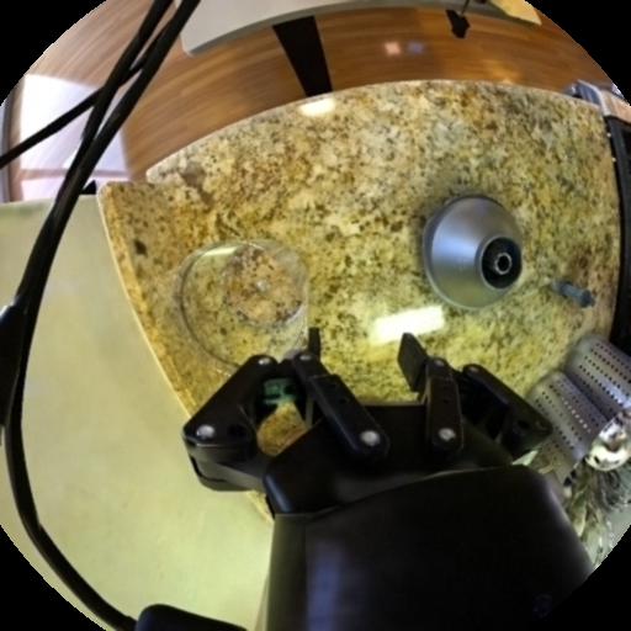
- estimated depth of the clear round container at pixel 266,311: 33.3 centimetres
- estimated depth of the spot at 456,316: 31.5 centimetres
- estimated depth of the spot at 510,152: 22.3 centimetres
- estimated depth of the spot at 234,149: 26.2 centimetres
- estimated depth of the spot at 467,158: 23.9 centimetres
- estimated depth of the grey lid at pixel 476,266: 21.5 centimetres
- estimated depth of the food processor blade at pixel 565,291: 26.3 centimetres
- the spot at 394,348 camera depth: 34.1 centimetres
